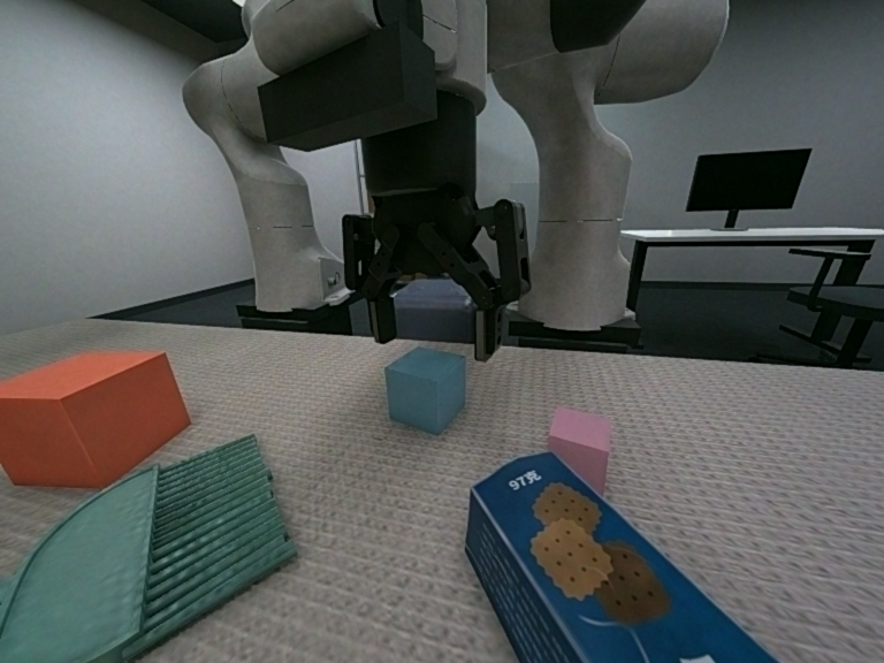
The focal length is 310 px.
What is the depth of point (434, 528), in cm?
17.5
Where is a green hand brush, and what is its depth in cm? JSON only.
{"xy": [90, 600], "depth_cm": 13.9}
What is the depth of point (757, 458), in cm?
21.7
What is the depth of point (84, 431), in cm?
19.5
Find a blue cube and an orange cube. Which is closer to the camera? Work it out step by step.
Blue cube: pixel (429, 404), depth ≈ 24.2 cm
Orange cube: pixel (106, 429), depth ≈ 20.7 cm
Depths: 20.7 < 24.2
Closer: orange cube
